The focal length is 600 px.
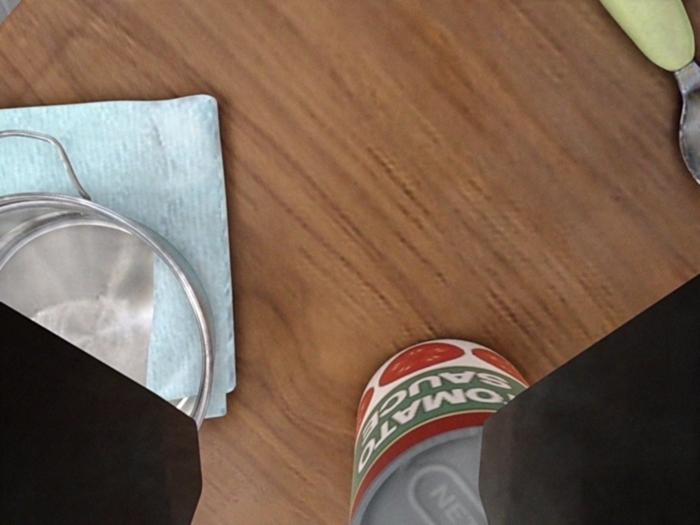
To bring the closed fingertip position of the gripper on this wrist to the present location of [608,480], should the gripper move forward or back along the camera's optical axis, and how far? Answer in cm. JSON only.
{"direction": "back", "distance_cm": 3.9}

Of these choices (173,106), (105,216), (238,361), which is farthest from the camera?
(238,361)

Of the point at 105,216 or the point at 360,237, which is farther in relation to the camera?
the point at 360,237

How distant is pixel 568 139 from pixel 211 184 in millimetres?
123

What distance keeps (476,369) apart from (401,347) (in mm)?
43

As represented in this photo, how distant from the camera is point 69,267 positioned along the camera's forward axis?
0.678 ft

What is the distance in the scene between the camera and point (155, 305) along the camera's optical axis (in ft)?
0.681

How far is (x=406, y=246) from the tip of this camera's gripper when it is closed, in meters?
0.135

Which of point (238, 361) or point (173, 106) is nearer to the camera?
point (173, 106)

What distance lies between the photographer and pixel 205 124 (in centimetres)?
20.1

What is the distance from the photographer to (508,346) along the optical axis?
0.217m

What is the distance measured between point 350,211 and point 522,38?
8.3 centimetres

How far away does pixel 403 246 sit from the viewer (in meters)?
0.214

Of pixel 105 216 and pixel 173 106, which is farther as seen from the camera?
pixel 173 106

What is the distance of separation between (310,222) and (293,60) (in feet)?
0.185

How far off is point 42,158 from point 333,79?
0.336 ft

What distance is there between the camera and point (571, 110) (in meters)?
0.206

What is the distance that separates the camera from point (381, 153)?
0.211 meters

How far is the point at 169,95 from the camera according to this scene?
8.33 inches

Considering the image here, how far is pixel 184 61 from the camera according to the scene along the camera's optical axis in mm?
210

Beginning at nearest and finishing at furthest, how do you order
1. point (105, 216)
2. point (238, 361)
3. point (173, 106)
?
point (105, 216), point (173, 106), point (238, 361)

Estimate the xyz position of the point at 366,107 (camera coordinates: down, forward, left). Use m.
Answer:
(-0.054, 0.209, -0.006)

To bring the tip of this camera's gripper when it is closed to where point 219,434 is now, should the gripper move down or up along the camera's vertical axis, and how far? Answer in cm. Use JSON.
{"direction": "down", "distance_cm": 3.8}

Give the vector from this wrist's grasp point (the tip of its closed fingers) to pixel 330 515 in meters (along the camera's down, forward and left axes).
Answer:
(0.069, 0.142, 0.006)

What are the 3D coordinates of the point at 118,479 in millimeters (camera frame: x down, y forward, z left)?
(21, 57, 22)

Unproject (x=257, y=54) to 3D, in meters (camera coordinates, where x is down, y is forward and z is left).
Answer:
(-0.072, 0.209, 0.032)

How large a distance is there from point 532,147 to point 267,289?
4.18 inches
